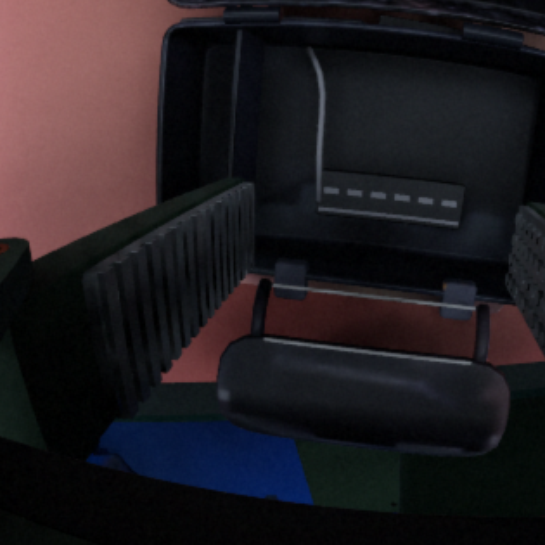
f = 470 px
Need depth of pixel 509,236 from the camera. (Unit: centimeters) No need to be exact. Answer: Looks like 15 centimeters.
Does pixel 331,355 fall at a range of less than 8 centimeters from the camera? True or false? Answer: False.
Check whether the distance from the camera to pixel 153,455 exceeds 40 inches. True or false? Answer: True.
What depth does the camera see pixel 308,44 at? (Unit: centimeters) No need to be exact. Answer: That's 15 centimeters.
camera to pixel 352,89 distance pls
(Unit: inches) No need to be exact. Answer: It's 6 inches away.
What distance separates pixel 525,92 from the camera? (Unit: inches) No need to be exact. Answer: The camera is 5 inches from pixel 525,92.
